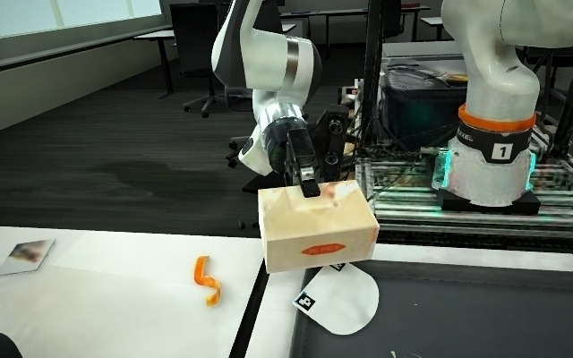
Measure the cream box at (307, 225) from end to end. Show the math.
Physical size ≈ 14.0 cm
Edges: (260, 232), (375, 216)
Size in pixels = sqrt((375 - 260)^2 + (232 - 216)^2) = 116 px
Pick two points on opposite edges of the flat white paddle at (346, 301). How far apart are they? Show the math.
Physical size ≈ 9.2 cm
Edges: (314, 277), (370, 319)
Size in pixels = sqrt((370 - 314)^2 + (319 - 277)^2) = 70 px
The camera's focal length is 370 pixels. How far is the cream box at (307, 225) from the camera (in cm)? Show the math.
Depth = focal length * physical size / size in pixels = 370 * 14.0 / 116 = 44.7 cm
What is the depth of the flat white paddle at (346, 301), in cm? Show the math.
Depth = focal length * physical size / size in pixels = 370 * 9.2 / 70 = 48.6 cm
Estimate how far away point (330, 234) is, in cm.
43.5
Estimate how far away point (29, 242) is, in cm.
71.2
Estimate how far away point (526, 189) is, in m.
0.724
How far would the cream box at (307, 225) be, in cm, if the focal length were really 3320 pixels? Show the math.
Depth = focal length * physical size / size in pixels = 3320 * 14.0 / 116 = 400.7 cm
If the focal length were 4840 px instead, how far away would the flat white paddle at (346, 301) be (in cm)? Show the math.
Depth = focal length * physical size / size in pixels = 4840 * 9.2 / 70 = 636.1 cm
